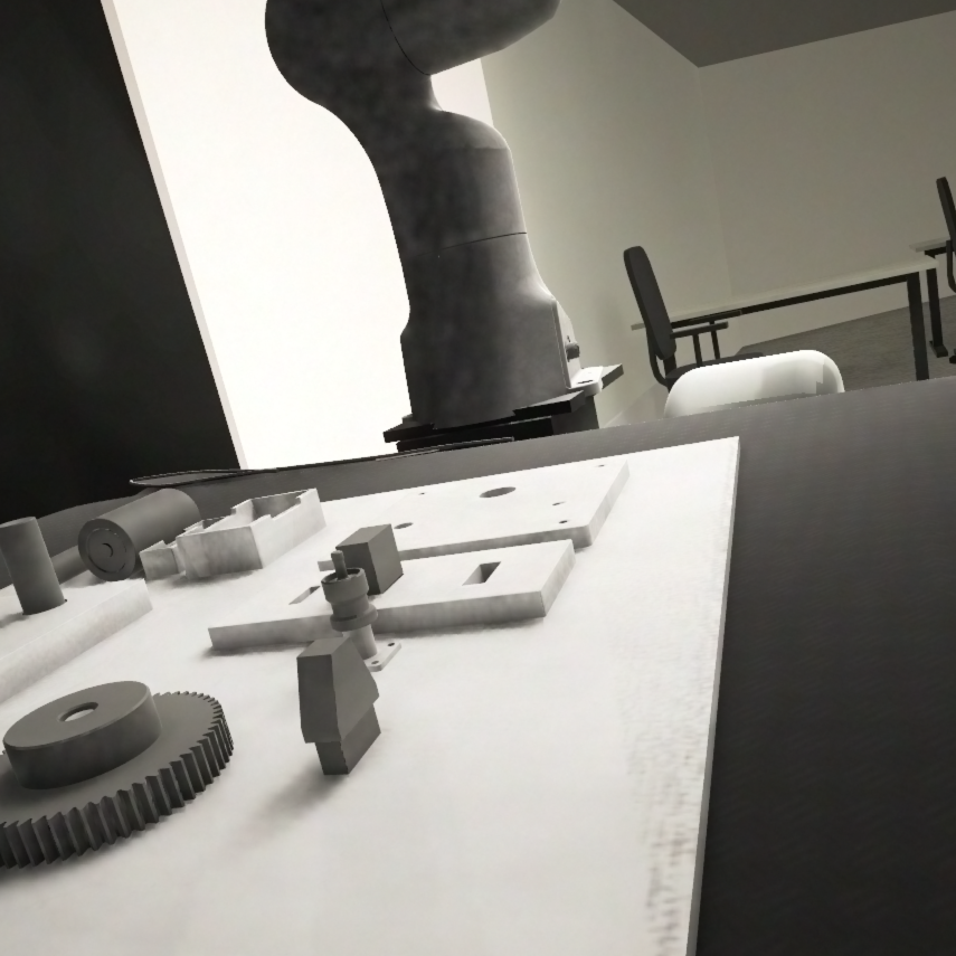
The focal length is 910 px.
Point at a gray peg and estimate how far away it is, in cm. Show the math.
Position in the image: (41, 583)
Endpoints: (13, 521), (45, 610)
Span in the image = √((45 - 13)² + (610 - 521)²) = 95 px
Physical span ≈ 3.7 cm
Depth = focal length · physical span / span in the image = 910 · 3.7 / 95 = 35.4 cm
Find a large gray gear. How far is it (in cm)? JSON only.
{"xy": [122, 782], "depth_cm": 19.7}
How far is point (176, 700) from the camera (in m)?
0.238
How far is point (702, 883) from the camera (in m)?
0.150
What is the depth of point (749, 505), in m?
0.355
